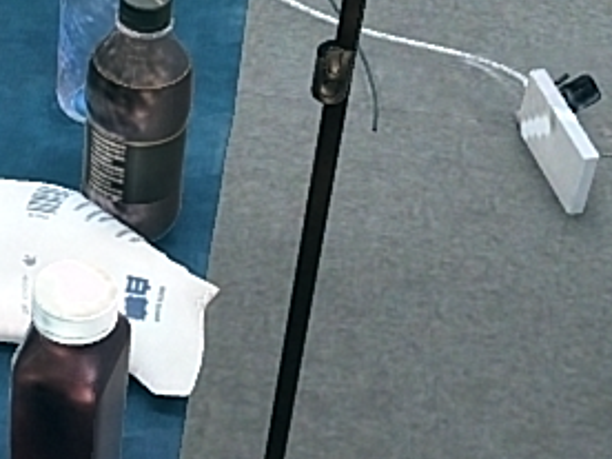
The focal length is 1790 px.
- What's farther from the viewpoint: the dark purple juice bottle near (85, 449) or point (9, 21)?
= point (9, 21)
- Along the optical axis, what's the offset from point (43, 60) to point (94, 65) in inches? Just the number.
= -8.1
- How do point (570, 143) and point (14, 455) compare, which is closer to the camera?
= point (14, 455)
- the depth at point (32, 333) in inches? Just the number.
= 32.9
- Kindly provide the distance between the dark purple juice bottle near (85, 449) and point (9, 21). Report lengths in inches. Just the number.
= 19.1
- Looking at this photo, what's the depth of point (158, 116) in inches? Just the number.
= 40.0
